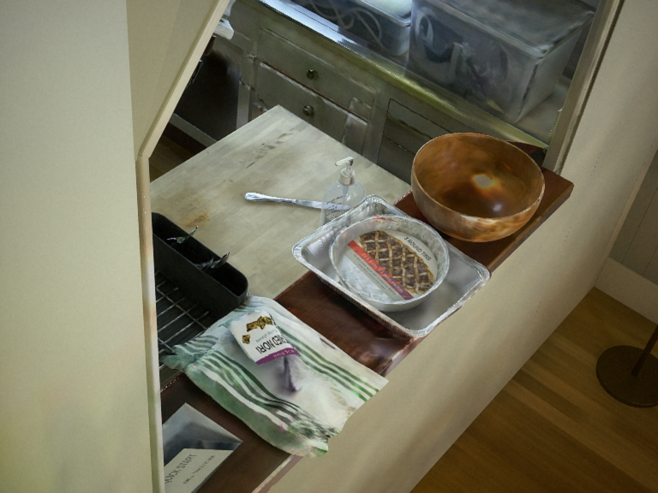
point (487, 375) or the large wooden bowl located at (484, 193) in front:
the large wooden bowl located at (484, 193)
point (517, 287) farther than point (374, 245) by:
0.57 metres
more distant of the kitchen drawer located at (356, 94) / point (236, 313):
the kitchen drawer located at (356, 94)
the round foil pan located at (371, 274) observed depth:
1.84 metres
camera proximity point (183, 239) vs point (346, 135):
point (183, 239)
lens-to-point (197, 258) distance:
1.92 metres
